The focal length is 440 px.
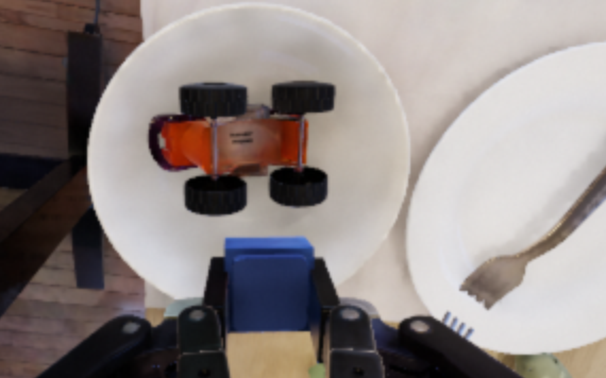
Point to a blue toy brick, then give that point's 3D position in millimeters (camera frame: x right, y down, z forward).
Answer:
(258,302), at (-16, 40, 152)

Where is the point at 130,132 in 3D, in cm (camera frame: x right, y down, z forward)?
(-7.8, -2.5, 19.2)

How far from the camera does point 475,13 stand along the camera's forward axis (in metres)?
0.227

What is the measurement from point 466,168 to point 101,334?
0.196 m

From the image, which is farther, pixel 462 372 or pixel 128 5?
pixel 128 5

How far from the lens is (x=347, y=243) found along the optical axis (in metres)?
0.221

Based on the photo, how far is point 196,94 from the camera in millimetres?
164

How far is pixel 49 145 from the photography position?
3.489 ft

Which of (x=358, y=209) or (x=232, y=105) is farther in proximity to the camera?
(x=358, y=209)

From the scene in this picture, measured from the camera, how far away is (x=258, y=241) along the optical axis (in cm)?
16.6

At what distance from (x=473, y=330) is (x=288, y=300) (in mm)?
158

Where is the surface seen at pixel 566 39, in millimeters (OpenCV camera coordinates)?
(127, -73, 241)

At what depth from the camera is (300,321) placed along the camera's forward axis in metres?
0.155

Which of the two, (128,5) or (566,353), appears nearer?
(566,353)

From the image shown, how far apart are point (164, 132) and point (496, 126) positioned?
0.528ft

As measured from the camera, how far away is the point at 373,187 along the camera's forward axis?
21.7 centimetres

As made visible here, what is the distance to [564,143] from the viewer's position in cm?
25.7

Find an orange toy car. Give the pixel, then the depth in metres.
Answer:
[234, 128], 0.202 metres

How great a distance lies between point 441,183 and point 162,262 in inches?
5.71
